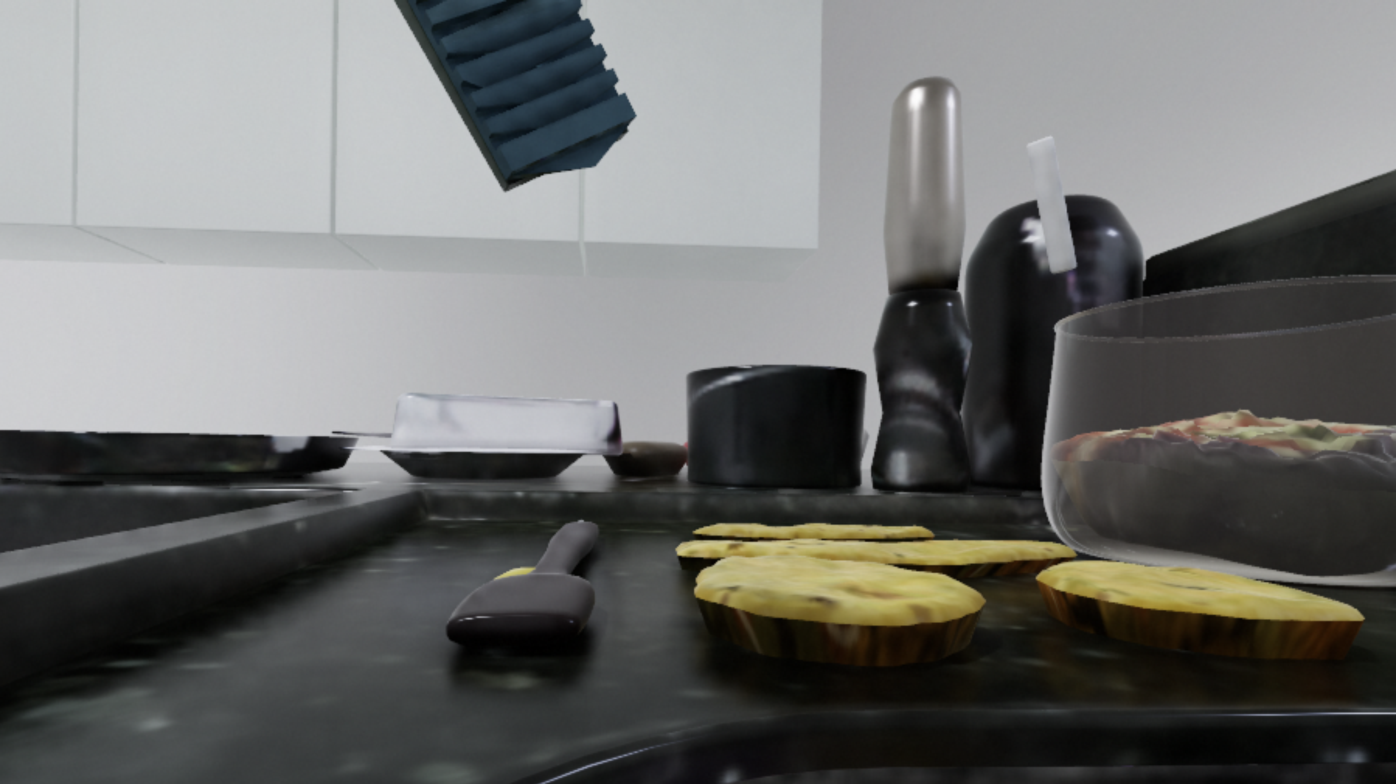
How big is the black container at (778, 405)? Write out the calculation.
True size ≈ 14.2 cm
Edges: (686, 426), (863, 426)
Apparent size = 863 - 686 = 177 px
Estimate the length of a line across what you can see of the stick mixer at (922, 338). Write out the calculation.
True size ≈ 30.6 cm
Edges: (921, 492), (926, 77)
Apparent size = √((926 - 921)² + (492 - 77)²) = 415 px
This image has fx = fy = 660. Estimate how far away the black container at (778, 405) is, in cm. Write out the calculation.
Depth = focal length × true size / apparent size = 660 × 14.2 / 177 = 52.9 cm
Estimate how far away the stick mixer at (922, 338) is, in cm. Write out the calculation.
Depth = focal length × true size / apparent size = 660 × 30.6 / 415 = 48.7 cm
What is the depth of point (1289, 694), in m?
0.140
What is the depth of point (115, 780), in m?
0.097
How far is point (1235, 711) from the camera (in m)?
0.131
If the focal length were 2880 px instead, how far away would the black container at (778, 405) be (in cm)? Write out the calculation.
Depth = focal length × true size / apparent size = 2880 × 14.2 / 177 = 231.1 cm
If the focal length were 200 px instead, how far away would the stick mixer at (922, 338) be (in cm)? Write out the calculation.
Depth = focal length × true size / apparent size = 200 × 30.6 / 415 = 14.7 cm
